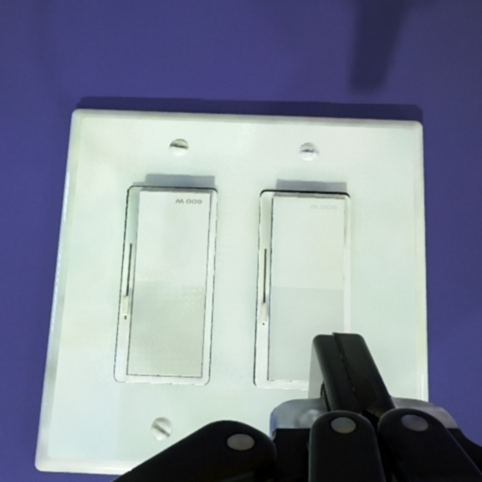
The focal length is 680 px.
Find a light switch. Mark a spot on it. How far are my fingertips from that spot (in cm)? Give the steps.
Where the fingertips would meet: pixel (333, 371), depth: about 16.4 cm
Light switch: pixel (314, 227), depth: about 23.0 cm
Ahead = object depth - fingertip depth = 23.0 - 16.4 = 6.6 cm
Right of the fingertips: about 0.4 cm
Down from the fingertips: about -3.6 cm
Total distance = sqrt(ahead^2 + right^2 + down^2) = sqrt(6.6^2 + 0.4^2 + (-3.6)^2) = 7.5 cm
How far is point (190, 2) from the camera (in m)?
0.26
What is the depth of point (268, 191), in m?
0.24
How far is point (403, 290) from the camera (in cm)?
22.8
